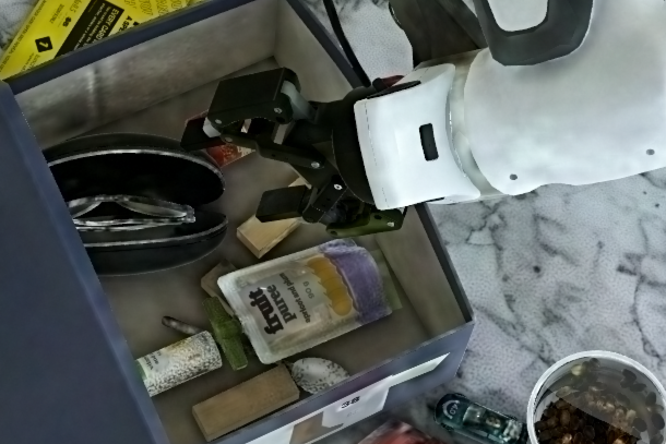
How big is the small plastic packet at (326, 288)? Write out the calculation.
Actual size ~ 11.2 cm
Edge pixels: (239, 322), (378, 268)
Apparent size = sqrt((378 - 239)**2 + (322 - 268)**2) = 149 px
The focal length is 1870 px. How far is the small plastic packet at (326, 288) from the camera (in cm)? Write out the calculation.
Distance from the camera = focal length * actual size / apparent size = 1870 * 11.2 / 149 = 140.6 cm
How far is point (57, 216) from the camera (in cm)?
127.1
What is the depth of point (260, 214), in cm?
124.7
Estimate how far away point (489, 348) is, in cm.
140.2
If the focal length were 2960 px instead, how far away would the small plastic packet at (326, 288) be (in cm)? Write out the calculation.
Distance from the camera = focal length * actual size / apparent size = 2960 * 11.2 / 149 = 222.5 cm
